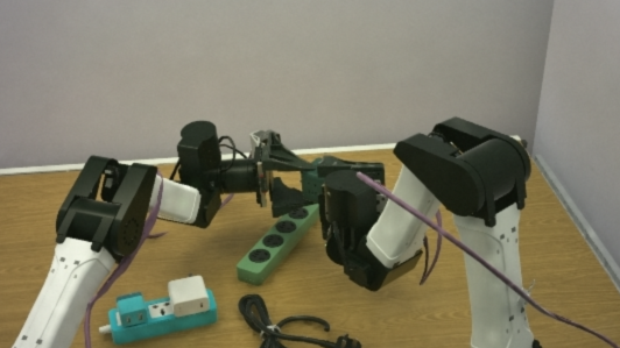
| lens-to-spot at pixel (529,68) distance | 1.67 m |
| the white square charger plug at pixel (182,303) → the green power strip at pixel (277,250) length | 0.21 m |
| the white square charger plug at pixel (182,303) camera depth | 1.20 m |
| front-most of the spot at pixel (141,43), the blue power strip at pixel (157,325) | The blue power strip at pixel (157,325) |
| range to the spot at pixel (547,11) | 1.60 m |
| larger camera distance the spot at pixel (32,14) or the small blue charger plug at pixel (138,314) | The spot at pixel (32,14) |
